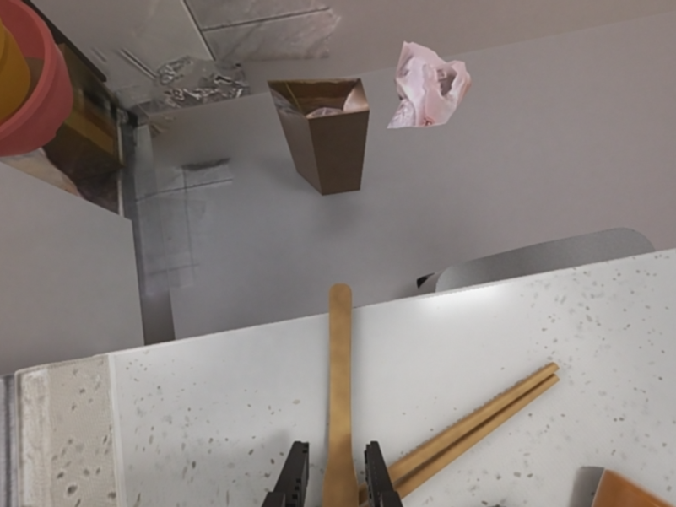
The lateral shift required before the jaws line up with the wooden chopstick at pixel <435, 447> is 5.4 cm right.
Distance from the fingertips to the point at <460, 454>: 7.3 cm.
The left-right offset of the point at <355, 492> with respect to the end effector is 1.0 cm right.
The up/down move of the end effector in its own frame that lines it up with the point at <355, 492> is 2.7 cm down.
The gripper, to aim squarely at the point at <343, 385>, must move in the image up.
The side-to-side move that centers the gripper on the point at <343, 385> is 0.3 cm right.
